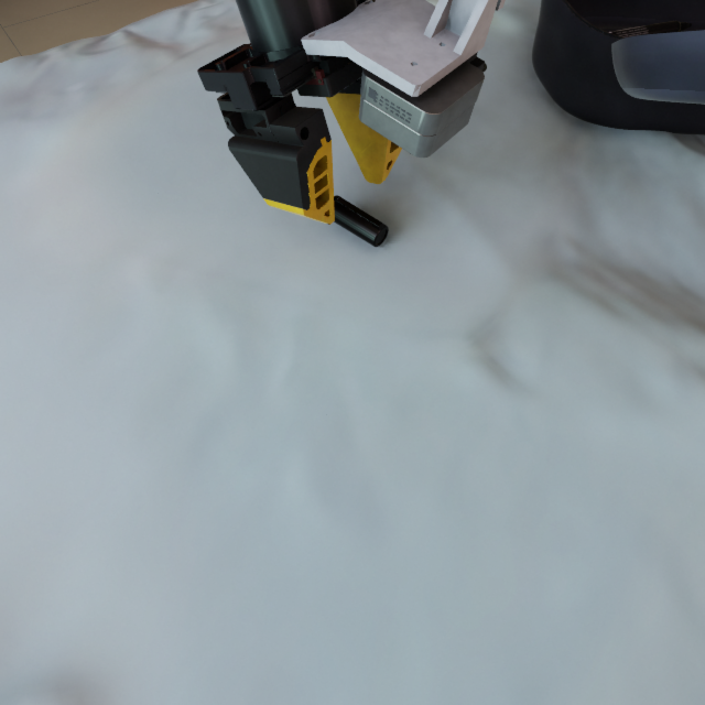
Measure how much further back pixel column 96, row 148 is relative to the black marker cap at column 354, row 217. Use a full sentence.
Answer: How much farther pixel column 96, row 148 is than the black marker cap at column 354, row 217 from the camera: 58 mm.
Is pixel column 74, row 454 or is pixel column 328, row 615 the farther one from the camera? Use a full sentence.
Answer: Between pixel column 328, row 615 and pixel column 74, row 454, the one that lies farther from the camera is pixel column 74, row 454.
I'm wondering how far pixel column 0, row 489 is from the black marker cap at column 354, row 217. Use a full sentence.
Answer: Going straight from the black marker cap at column 354, row 217 to pixel column 0, row 489 covers 255 mm.
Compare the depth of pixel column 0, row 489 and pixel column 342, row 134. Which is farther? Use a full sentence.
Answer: Between pixel column 0, row 489 and pixel column 342, row 134, the more distant from the lens is pixel column 342, row 134.
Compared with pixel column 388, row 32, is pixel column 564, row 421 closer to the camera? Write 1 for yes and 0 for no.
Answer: 0
